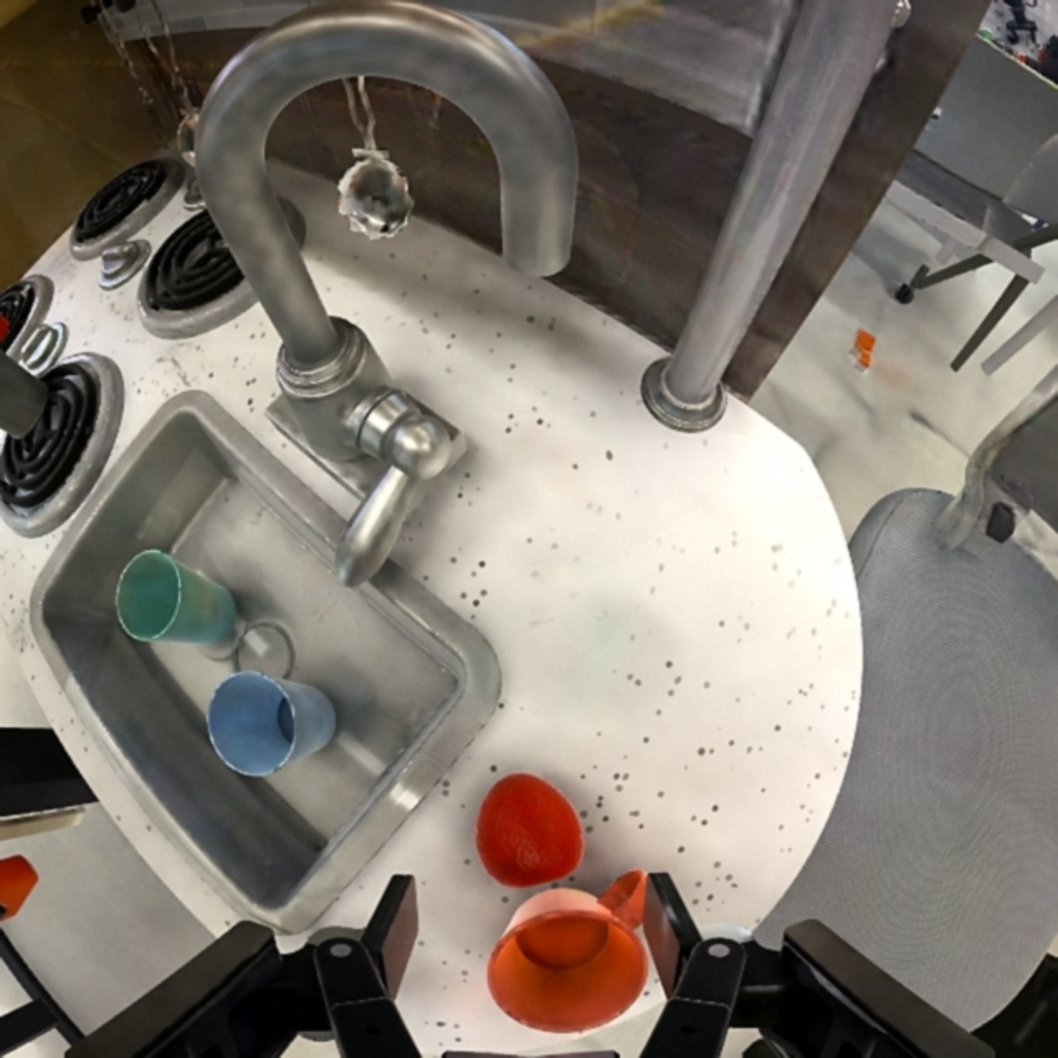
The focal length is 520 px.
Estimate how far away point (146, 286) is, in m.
0.261
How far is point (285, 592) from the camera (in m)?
0.288
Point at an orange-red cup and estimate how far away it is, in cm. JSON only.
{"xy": [602, 972], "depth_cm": 15.9}
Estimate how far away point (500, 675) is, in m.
0.209
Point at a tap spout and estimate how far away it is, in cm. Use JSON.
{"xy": [247, 109], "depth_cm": 7.4}
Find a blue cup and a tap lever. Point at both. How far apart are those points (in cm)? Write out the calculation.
Blue cup: at (285, 713), depth ≈ 26.6 cm
Tap lever: at (415, 442), depth ≈ 18.5 cm
Difference across the image ≈ 16.9 cm
Depth difference = 26.6 - 18.5 = 8.1 cm
Straight-line distance = sqrt(difference across the image^2 + depth difference^2) = sqrt(16.9^2 + 8.1^2) = 18.7 cm
